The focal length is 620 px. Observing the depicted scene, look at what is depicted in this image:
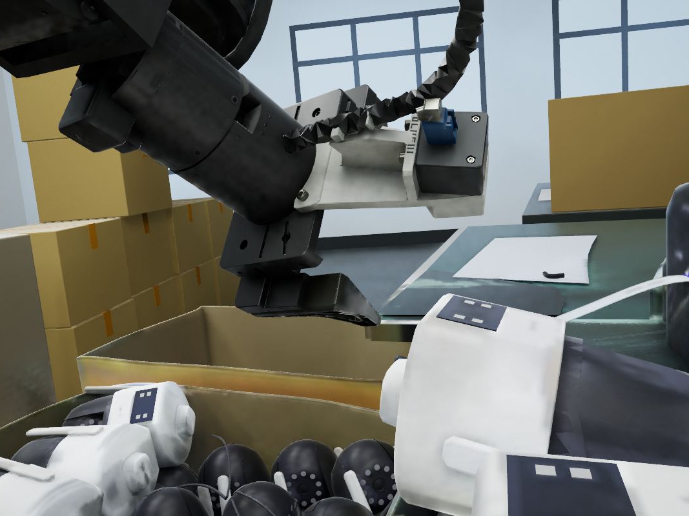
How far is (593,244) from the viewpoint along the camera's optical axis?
1.55 metres

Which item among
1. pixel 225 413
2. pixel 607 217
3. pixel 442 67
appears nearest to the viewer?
pixel 442 67

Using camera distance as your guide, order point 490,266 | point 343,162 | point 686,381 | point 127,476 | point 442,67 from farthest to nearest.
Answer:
1. point 490,266
2. point 127,476
3. point 686,381
4. point 343,162
5. point 442,67

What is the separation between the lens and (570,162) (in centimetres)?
218.9

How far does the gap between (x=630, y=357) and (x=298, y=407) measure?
689 mm

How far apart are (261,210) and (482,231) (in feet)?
5.73

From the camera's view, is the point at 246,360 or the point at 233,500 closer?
the point at 233,500

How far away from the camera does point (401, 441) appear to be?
0.36 metres

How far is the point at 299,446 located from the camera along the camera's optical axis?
0.92 metres

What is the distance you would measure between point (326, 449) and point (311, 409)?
7.7 centimetres

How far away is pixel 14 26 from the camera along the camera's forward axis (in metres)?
0.21

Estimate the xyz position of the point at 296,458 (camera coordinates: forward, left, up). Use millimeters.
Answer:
(898, 71, -292)

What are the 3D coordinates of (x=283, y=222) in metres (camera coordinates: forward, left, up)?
(0.313, 0.031, 0.018)

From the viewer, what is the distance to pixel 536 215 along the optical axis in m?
2.21

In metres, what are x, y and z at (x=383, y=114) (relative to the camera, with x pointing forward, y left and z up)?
(0.268, -0.017, 0.062)

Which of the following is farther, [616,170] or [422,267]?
[616,170]

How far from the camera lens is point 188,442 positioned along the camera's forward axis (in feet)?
3.30

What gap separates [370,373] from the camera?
1472 millimetres

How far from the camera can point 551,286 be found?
1.13 m

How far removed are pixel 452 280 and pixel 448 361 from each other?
0.89 m

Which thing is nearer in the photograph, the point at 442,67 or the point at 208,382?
the point at 442,67

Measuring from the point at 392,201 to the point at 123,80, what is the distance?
12.7 cm

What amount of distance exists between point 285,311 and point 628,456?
19.8cm
